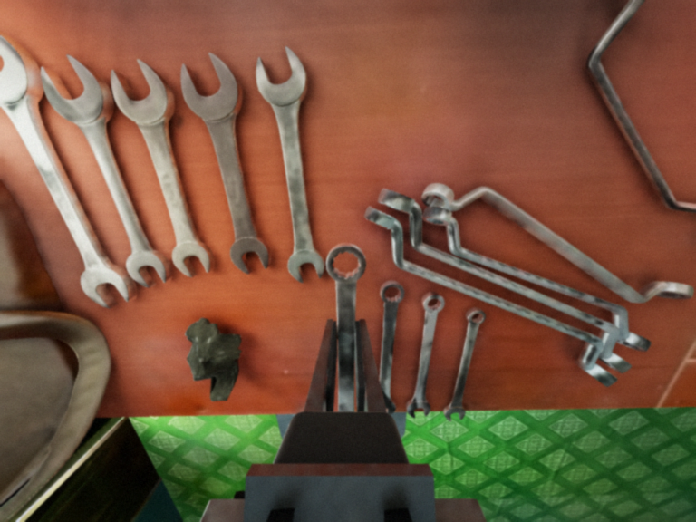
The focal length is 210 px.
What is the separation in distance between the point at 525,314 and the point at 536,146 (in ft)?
0.400

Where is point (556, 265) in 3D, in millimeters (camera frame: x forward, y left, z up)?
(166, -169, -3)

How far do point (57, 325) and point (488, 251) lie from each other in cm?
34.9

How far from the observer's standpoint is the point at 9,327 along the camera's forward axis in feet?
0.478

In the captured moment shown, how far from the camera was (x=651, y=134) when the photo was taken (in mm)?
137

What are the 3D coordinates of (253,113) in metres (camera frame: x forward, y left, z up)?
(0.135, 0.062, 0.097)

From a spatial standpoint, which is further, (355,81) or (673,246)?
(673,246)

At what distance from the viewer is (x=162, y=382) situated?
0.206 metres

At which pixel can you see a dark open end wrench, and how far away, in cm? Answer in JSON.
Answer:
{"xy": [225, 103], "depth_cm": 12.8}

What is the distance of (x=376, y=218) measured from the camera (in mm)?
134

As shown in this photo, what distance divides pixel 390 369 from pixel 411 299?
72 millimetres

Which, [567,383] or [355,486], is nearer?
[355,486]

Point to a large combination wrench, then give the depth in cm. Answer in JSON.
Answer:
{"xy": [343, 292], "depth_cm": 13.0}

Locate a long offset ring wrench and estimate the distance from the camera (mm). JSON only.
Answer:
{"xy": [378, 217], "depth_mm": 134}

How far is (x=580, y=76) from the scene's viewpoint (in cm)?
12.8

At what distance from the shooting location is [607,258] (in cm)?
16.4

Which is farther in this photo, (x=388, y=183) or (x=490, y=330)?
(x=490, y=330)

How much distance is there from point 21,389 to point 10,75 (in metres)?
0.227

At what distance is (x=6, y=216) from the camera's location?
14.8 centimetres

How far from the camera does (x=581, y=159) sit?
142 millimetres
